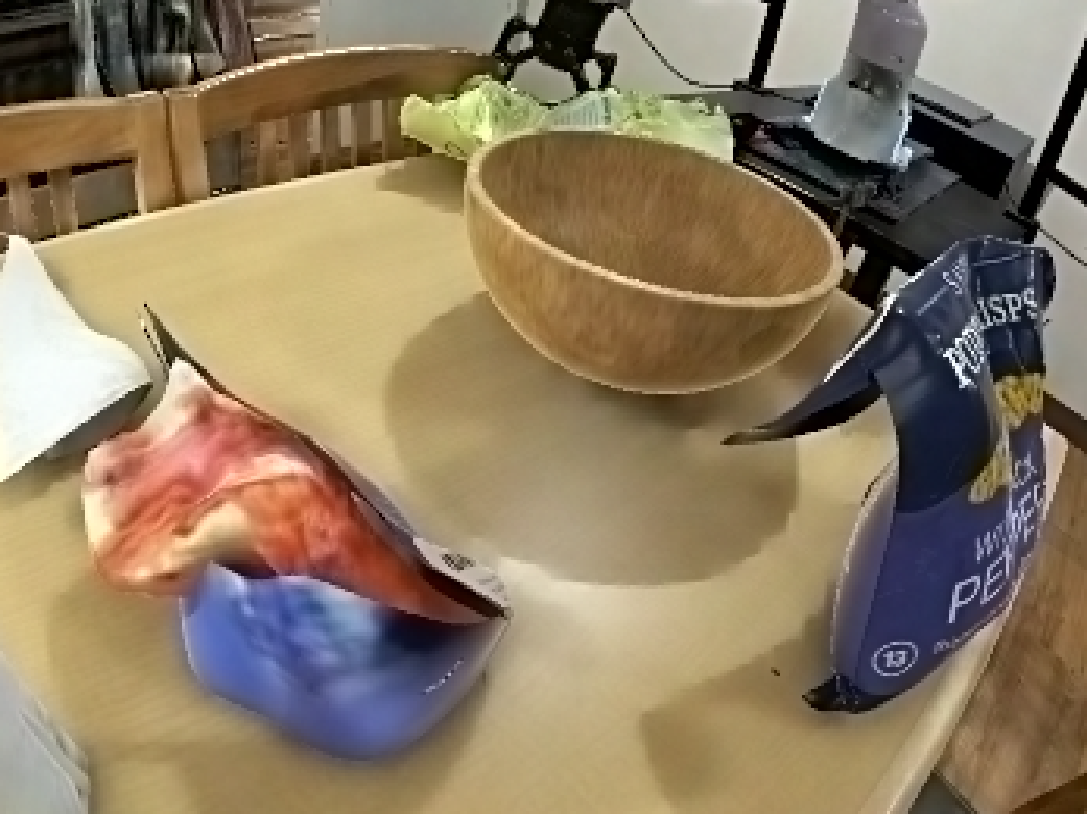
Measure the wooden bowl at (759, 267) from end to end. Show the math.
Real size ≈ 23.5 cm
Endpoints: (464, 220), (823, 309)
Size in the image = √((823 - 464)² + (309 - 220)²) = 370 px
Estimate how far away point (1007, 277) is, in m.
0.35
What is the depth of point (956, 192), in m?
1.09
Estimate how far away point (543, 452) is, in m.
0.45
